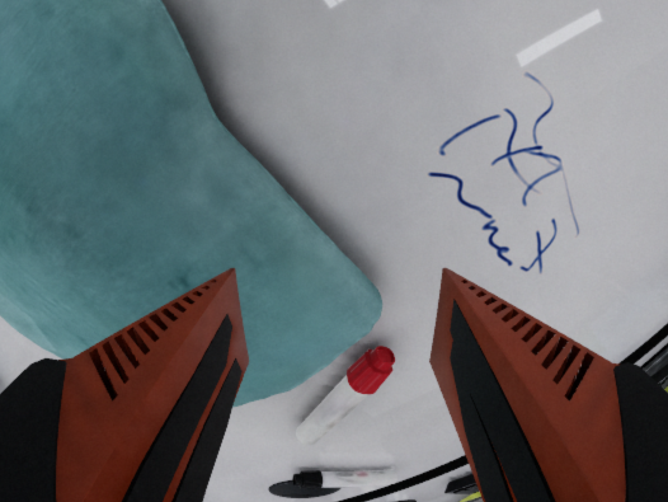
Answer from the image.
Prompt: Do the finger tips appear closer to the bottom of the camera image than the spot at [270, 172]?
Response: Yes

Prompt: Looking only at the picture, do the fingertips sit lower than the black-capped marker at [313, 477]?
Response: No

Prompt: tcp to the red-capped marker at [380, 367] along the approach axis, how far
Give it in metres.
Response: Roughly 0.084 metres

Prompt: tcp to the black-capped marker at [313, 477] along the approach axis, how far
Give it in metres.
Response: Roughly 0.137 metres

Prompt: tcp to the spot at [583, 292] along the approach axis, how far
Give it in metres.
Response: Roughly 0.119 metres

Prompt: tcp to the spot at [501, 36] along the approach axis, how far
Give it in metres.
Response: Roughly 0.065 metres

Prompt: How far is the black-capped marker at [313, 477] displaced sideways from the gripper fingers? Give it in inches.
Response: Left 1.2 inches

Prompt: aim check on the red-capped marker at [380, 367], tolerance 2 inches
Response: No

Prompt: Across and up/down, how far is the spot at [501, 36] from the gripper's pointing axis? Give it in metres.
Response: Right 0.061 metres, then up 0.080 metres

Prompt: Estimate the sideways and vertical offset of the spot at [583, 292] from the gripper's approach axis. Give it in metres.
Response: Right 0.172 metres, then down 0.062 metres

